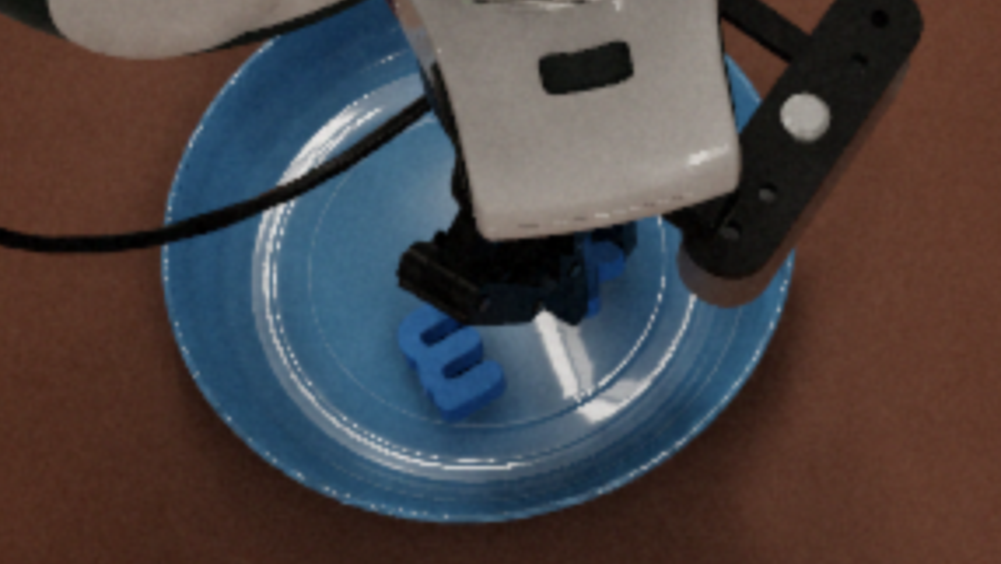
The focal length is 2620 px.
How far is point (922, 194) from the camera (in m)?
0.867
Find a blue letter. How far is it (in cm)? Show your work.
Pixel: (470, 345)
Edges: (416, 310), (482, 409)
Span in the image = √((482 − 416)² + (409 − 310)²) = 119 px
Actual span ≈ 3.8 cm
Depth = focal length × actual span / span in the image = 2620 × 3.8 / 119 = 83.7 cm
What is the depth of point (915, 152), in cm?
87.6
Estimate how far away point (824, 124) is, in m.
0.654
